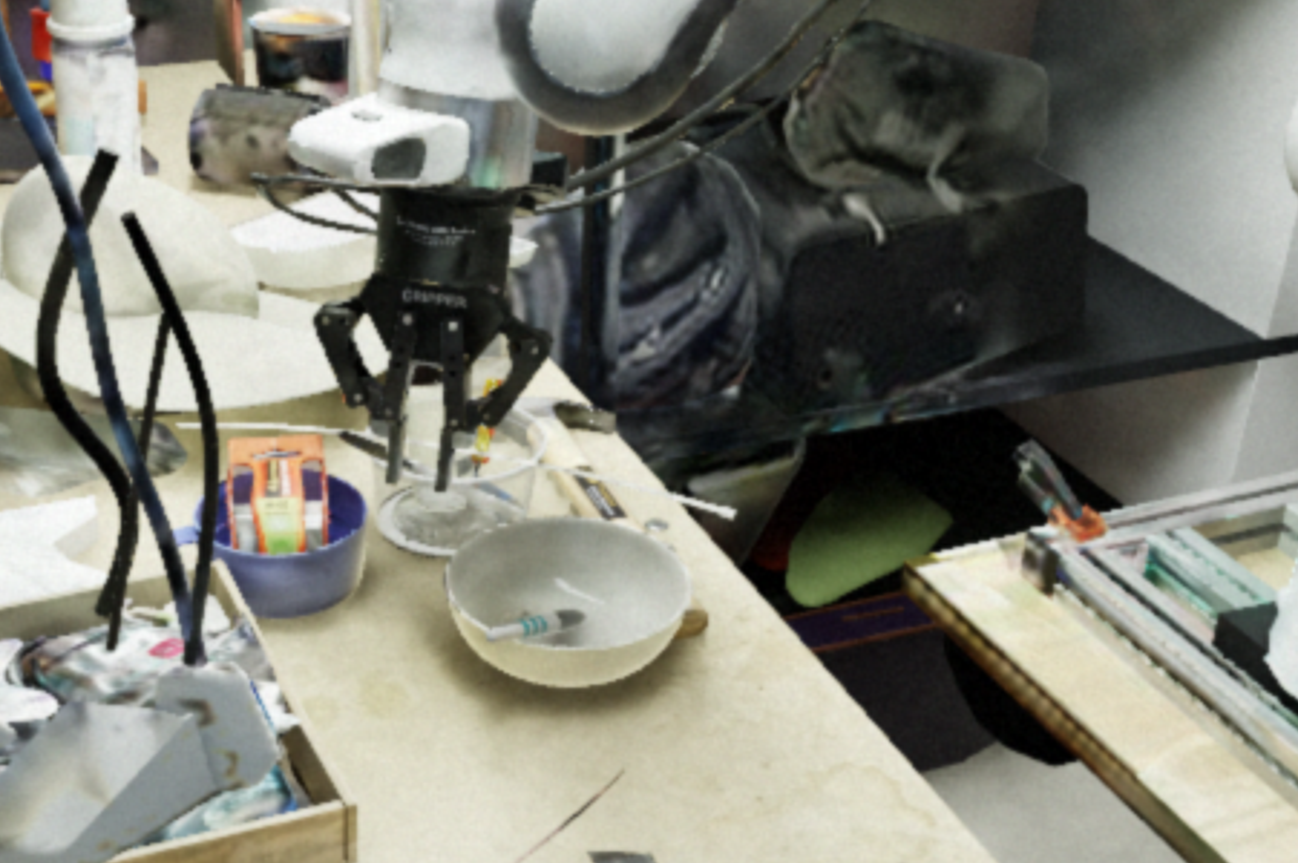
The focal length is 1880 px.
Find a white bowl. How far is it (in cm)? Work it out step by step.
Position in the image: (654, 602)
Edges: (448, 601), (690, 601)
Size in the image = 690 - 448 = 242 px
Actual size ≈ 13.7 cm
Depth = focal length × actual size / size in the image = 1880 × 13.7 / 242 = 106.4 cm
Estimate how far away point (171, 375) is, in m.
1.271
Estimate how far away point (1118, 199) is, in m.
2.503
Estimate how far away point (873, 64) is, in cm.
203.4
